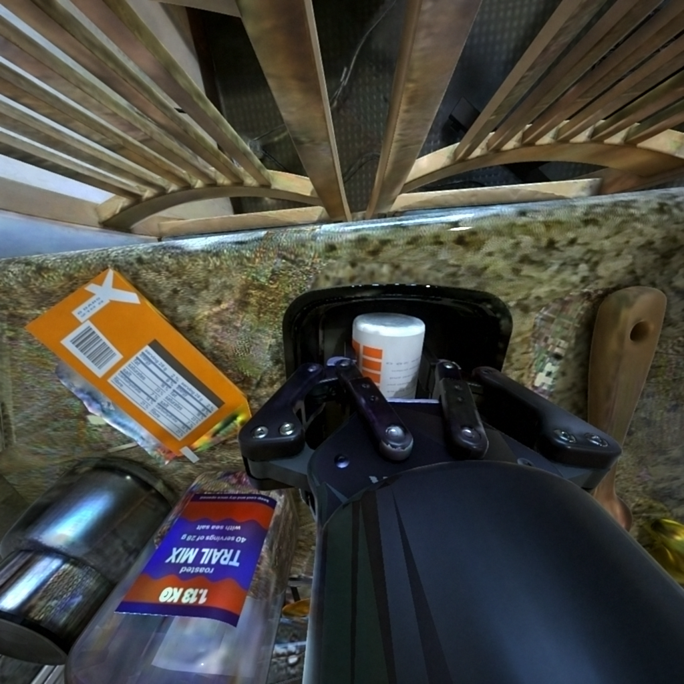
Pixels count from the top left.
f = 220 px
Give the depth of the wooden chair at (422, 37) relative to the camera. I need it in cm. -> 12.8 cm
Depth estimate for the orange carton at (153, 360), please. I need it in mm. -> 177 mm
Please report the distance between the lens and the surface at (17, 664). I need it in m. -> 0.306 m
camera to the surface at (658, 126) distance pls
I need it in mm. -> 274 mm
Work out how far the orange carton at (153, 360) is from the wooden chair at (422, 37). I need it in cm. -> 28.2 cm
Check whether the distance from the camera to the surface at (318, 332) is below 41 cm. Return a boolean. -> true
